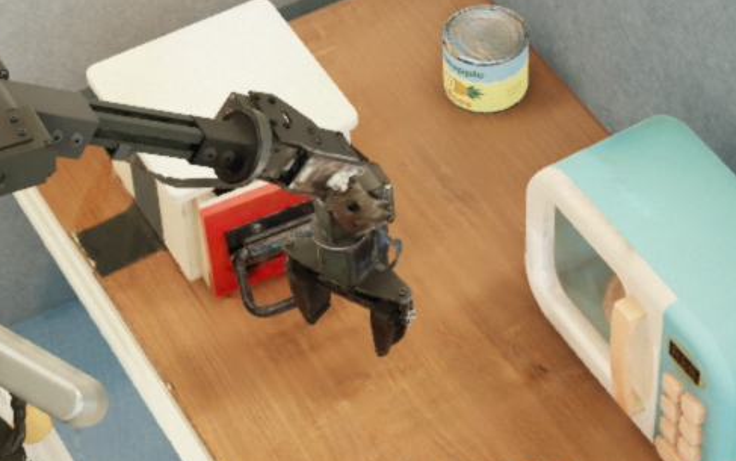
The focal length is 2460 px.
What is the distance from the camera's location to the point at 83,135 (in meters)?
1.41

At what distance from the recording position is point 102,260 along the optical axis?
1770mm

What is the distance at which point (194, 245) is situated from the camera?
1726 millimetres

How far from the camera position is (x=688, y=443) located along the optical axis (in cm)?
157.0

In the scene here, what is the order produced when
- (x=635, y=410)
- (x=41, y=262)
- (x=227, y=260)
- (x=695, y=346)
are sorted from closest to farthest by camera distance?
(x=695, y=346)
(x=635, y=410)
(x=227, y=260)
(x=41, y=262)

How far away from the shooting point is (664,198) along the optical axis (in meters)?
1.58

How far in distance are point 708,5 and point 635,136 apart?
3.88 inches

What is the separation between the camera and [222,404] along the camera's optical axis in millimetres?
1678

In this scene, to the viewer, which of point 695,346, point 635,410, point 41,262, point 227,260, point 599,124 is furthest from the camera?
point 41,262

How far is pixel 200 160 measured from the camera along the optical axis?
1.47 meters

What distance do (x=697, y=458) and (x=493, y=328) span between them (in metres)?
0.20

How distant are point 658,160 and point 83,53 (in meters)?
0.50

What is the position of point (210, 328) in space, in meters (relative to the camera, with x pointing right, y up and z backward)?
(-0.110, -0.069, -1.723)

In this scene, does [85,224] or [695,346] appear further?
[85,224]

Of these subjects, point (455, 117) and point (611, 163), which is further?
point (455, 117)

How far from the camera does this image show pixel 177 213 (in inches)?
67.18

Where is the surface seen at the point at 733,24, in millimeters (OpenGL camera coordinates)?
(237, 133, -1600)

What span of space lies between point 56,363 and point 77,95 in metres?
0.22

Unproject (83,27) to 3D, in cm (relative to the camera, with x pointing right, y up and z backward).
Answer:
(-21.7, 15.4, -187.3)

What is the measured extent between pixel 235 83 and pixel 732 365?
0.44 meters

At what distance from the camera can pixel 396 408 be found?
5.475ft

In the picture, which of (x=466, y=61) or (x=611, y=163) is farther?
(x=466, y=61)

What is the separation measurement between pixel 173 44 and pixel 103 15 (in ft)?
0.42
